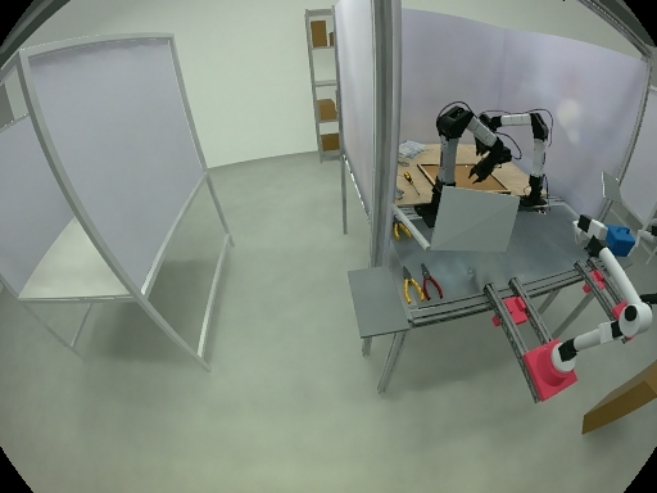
Judging from the image, how far is the clear plastic organizer box at (409,147) from the surface at (385,107)? [millimetres] Answer in a sentence.

Measured in 3D, the distance from the clear plastic organizer box at (409,147) to the surface at (385,107) is 1067 millimetres.

Compared with the surface at (385,107), is the clear plastic organizer box at (409,147) closer to the camera?

no

From where this photo was taken, how far away is the surface at (408,10)? [millimetres] Answer in a sentence.

The distance from the camera to the surface at (408,10) is 1060 millimetres.

